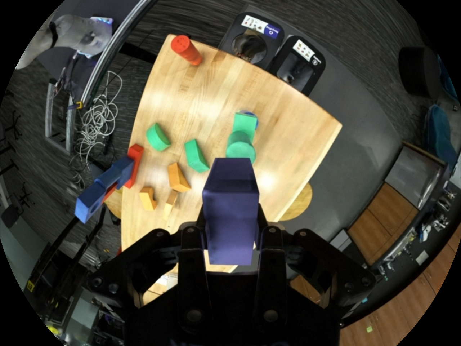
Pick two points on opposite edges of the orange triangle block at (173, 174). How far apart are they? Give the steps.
Real size ≈ 10.1 cm
Opposite edges: (168, 165), (183, 192)
Apparent size = sqrt((183 - 168)^2 + (192 - 165)^2) = 31 px
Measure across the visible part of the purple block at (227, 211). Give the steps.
Real size ≈ 3.6 cm
Opposite edges: (203, 211), (257, 211)
Apparent size = 257 - 203 = 54 px
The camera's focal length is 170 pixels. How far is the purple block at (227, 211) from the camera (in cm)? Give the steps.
Distance = focal length * real size / apparent size = 170 * 3.6 / 54 = 11.3 cm
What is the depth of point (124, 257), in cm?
6.4
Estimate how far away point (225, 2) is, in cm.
86.9
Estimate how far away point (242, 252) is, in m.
0.123
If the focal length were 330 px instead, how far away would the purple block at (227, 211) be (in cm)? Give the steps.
Distance = focal length * real size / apparent size = 330 * 3.6 / 54 = 22.0 cm
